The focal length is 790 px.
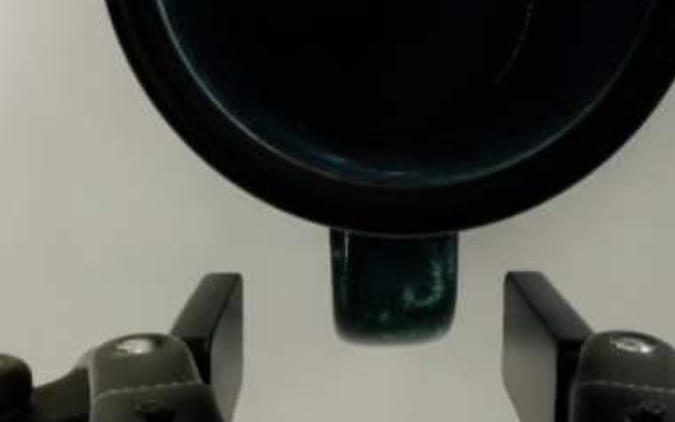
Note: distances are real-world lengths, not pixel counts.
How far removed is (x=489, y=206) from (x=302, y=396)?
0.417 ft

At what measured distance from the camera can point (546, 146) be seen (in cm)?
13.6

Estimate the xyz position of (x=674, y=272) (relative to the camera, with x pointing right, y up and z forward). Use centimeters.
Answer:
(10.0, -1.8, 23.5)

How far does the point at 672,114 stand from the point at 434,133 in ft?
0.235

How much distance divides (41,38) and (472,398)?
16.6 centimetres

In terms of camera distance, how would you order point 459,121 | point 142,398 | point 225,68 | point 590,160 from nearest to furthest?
point 142,398, point 590,160, point 225,68, point 459,121

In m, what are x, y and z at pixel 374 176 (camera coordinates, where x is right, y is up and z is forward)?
(0.007, 0.007, 0.151)

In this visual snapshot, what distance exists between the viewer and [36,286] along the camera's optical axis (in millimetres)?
237

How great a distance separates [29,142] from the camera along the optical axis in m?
0.230

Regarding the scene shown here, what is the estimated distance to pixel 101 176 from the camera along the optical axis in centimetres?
23.2

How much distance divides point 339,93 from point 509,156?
0.273 feet

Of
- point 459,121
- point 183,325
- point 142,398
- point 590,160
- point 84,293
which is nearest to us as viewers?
point 142,398

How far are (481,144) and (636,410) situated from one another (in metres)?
0.107

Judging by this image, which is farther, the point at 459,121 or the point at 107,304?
the point at 107,304

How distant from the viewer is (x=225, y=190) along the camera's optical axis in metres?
0.232

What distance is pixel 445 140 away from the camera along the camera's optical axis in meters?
0.203

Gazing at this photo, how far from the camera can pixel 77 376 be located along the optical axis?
0.340 ft

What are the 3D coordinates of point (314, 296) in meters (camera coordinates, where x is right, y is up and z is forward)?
(-0.007, -0.026, 0.237)

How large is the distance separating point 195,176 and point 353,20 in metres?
0.065

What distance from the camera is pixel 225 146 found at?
13.4 centimetres

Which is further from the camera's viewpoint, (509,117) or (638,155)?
(638,155)

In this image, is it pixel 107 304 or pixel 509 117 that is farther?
pixel 107 304

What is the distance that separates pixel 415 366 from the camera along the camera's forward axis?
0.788 feet
